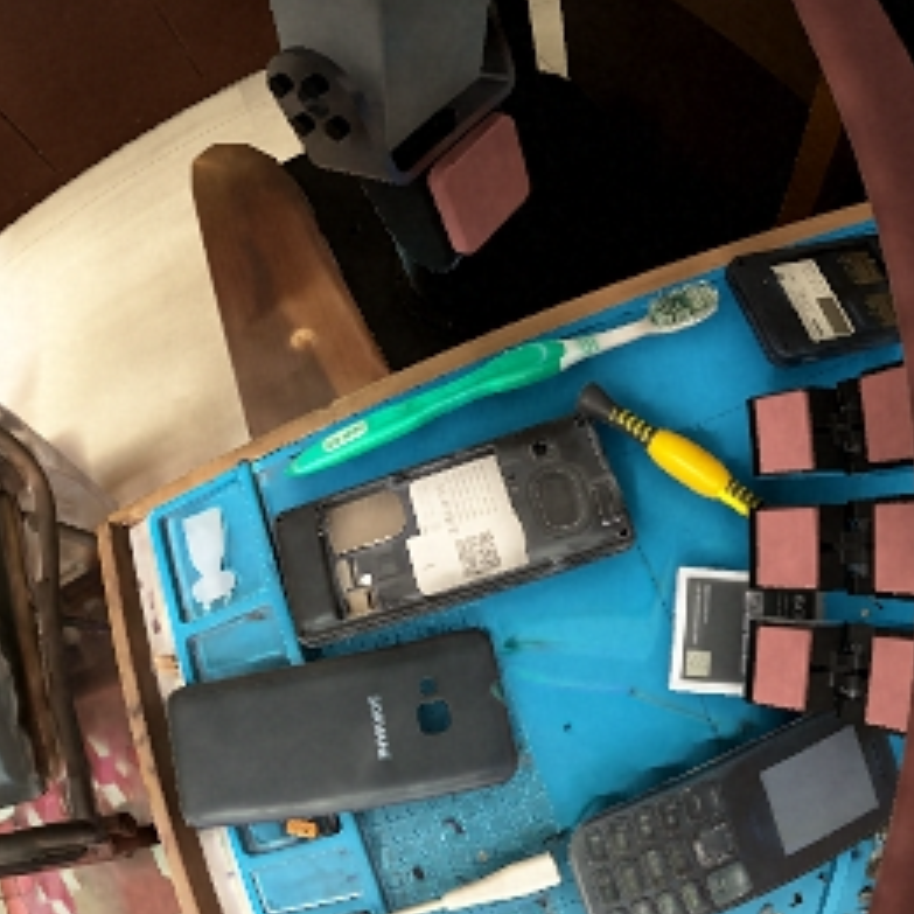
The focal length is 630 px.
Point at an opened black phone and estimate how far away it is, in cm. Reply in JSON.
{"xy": [499, 502], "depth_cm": 21.5}
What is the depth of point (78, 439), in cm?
131.3
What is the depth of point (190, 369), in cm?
126.5
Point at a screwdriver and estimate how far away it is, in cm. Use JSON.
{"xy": [593, 400], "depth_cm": 20.6}
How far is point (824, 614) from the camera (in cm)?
18.0
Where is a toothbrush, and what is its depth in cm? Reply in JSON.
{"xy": [548, 351], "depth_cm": 21.7}
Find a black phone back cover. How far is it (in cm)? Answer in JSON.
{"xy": [365, 723], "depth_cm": 20.6}
